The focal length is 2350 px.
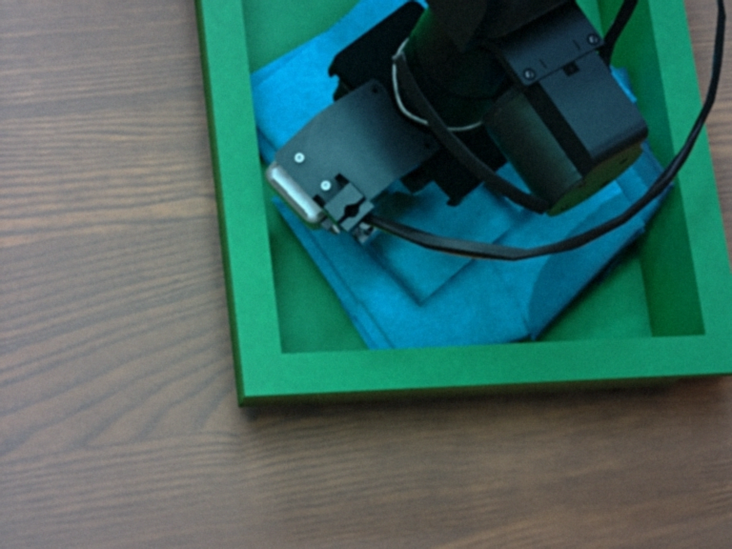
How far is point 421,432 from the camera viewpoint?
4.307 ft

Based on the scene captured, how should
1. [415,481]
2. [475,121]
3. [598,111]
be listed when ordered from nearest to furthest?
[598,111], [475,121], [415,481]

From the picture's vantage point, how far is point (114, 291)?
1.292 m

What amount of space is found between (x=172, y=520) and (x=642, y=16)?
0.399 metres

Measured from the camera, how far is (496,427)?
4.348 ft

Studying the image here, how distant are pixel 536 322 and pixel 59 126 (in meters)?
0.290

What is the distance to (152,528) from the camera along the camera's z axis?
1255 mm

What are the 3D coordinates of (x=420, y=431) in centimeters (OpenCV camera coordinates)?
(3.1, 8.8, 131.3)

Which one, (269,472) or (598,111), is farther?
(269,472)

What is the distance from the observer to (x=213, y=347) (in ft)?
4.254

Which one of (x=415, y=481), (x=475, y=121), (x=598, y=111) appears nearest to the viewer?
(x=598, y=111)

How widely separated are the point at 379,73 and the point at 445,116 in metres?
0.056

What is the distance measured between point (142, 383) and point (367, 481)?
0.135 metres

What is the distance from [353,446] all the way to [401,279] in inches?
3.84

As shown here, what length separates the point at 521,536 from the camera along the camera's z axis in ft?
4.292

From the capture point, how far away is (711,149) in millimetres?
1420

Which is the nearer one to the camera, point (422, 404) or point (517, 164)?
point (517, 164)

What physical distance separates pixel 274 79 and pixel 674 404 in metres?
0.297

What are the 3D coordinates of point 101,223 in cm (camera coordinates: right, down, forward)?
(-14.7, -2.8, 130.3)

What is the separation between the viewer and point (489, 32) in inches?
43.42

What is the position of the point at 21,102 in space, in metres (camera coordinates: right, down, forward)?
(-0.193, -0.096, 1.314)

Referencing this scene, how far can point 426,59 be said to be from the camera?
1.176m

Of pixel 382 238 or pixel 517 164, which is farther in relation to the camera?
pixel 382 238
